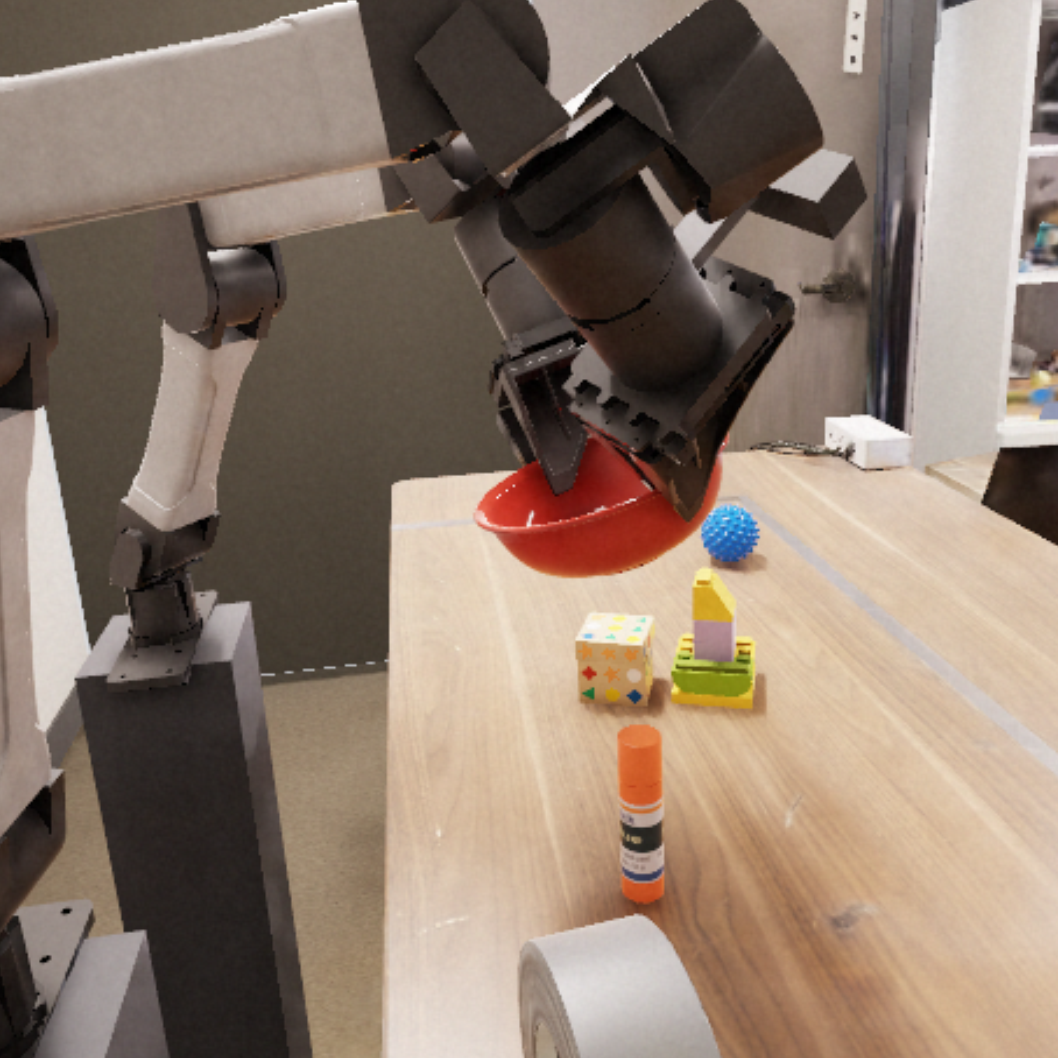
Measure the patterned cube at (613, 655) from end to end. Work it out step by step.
Physical size ≈ 7.3 cm
Edge pixels: (611, 703), (616, 615)
Size in pixels = √((616 − 611)² + (703 − 615)²) = 88 px
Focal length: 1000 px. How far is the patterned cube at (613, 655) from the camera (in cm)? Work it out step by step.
Distance from the camera = focal length × physical size / size in pixels = 1000 × 7.3 / 88 = 83.0 cm
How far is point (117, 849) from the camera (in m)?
0.975
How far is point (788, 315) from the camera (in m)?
0.455
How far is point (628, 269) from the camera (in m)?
0.391
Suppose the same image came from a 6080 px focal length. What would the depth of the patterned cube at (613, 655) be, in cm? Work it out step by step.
Distance from the camera = focal length × physical size / size in pixels = 6080 × 7.3 / 88 = 504.4 cm
